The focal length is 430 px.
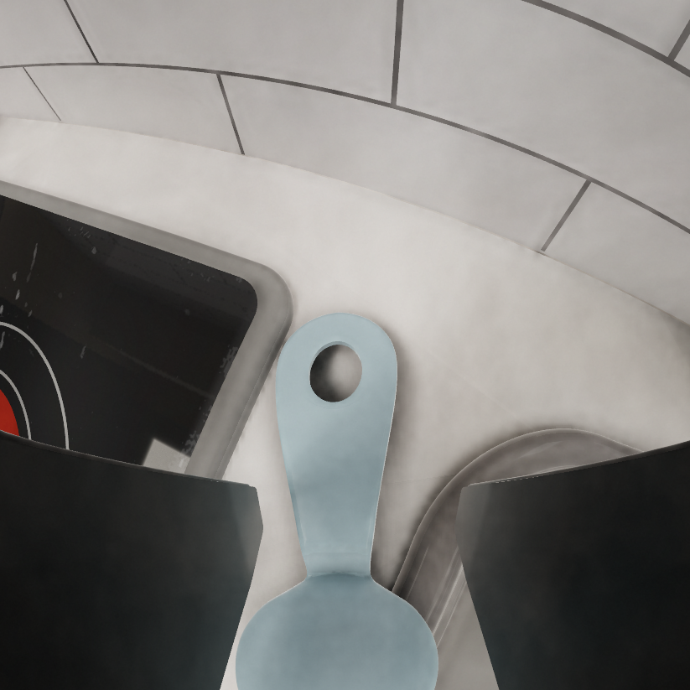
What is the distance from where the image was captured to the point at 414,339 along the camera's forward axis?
0.369 ft

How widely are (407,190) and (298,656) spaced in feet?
0.393

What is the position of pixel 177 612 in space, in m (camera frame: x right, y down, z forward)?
(-0.019, 0.030, 0.040)

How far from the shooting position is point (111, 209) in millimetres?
129

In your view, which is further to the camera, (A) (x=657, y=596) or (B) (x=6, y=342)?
(B) (x=6, y=342)

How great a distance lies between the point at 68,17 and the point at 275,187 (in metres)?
0.090

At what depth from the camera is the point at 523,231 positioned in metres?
0.114

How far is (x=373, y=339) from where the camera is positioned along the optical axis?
0.105 meters

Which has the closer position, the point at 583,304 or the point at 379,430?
the point at 379,430

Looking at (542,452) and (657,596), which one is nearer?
(657,596)

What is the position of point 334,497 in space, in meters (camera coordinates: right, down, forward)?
(-0.002, 0.031, 0.086)

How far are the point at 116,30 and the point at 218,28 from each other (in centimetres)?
3.7

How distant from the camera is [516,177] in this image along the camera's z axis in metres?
0.097

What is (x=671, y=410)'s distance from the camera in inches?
4.08

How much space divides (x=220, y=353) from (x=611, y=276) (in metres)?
0.114

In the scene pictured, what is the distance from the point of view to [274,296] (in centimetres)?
11.2

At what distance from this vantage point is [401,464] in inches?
4.06
